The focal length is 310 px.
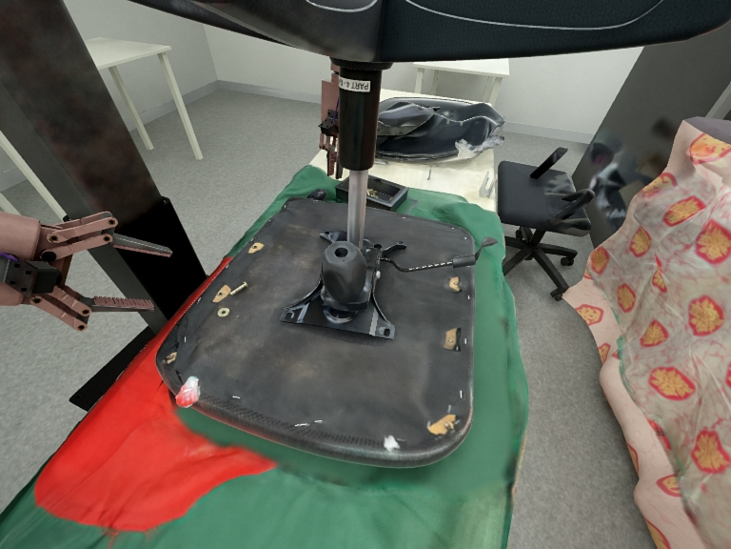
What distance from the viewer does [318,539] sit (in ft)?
1.152

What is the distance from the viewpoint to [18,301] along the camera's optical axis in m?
0.293

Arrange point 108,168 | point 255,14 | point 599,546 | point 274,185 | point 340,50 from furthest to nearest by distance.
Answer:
point 274,185
point 599,546
point 108,168
point 340,50
point 255,14

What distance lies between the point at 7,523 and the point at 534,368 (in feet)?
5.149

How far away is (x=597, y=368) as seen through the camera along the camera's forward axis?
1.404 meters

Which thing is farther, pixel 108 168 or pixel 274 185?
pixel 274 185

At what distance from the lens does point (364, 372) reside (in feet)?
1.382

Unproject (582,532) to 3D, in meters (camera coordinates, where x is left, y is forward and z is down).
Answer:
(-0.700, 0.999, 0.829)

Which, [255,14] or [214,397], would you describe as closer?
[255,14]

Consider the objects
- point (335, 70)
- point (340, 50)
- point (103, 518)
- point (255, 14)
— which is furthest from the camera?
point (335, 70)

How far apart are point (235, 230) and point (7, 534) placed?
178.6cm

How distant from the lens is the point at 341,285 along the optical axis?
1.411ft

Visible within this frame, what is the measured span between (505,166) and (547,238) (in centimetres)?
63.3

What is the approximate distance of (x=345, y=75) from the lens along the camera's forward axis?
34.8cm

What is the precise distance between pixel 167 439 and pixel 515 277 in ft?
5.857

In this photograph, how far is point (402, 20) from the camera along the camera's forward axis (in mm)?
292

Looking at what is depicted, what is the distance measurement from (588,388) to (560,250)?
768 millimetres

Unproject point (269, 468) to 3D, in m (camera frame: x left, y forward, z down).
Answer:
(0.123, 0.399, 0.249)

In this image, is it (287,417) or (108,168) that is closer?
(287,417)

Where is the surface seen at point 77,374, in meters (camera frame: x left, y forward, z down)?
(1.205, 1.299, 0.416)

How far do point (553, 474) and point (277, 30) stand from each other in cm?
145.6

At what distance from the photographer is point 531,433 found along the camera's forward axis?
1.202m

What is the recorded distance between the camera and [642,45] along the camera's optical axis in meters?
0.234
